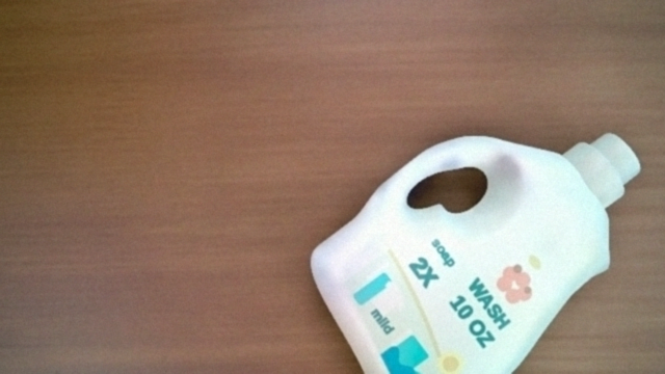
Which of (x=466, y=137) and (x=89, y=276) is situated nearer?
(x=466, y=137)

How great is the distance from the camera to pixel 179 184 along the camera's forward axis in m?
0.213

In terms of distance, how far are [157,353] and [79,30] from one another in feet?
0.336

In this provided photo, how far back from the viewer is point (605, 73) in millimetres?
208

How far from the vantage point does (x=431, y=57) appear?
0.209 meters

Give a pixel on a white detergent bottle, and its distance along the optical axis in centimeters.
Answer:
[479,278], 18.1 centimeters

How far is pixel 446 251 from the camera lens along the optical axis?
0.181 meters

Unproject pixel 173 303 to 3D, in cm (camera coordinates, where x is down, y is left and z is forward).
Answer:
(3.6, 4.9, 21.5)

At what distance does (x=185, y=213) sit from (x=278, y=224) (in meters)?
0.029

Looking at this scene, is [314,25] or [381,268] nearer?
[381,268]

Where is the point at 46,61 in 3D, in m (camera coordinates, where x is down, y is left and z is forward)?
(-0.038, 0.088, 0.212)

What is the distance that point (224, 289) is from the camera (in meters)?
0.214

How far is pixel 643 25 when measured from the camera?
0.207 m

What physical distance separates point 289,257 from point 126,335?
0.186ft

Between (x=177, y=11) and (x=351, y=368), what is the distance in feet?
0.399

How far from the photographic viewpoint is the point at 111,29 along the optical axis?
0.211 metres

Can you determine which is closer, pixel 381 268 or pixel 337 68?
pixel 381 268

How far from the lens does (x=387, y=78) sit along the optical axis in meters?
0.210
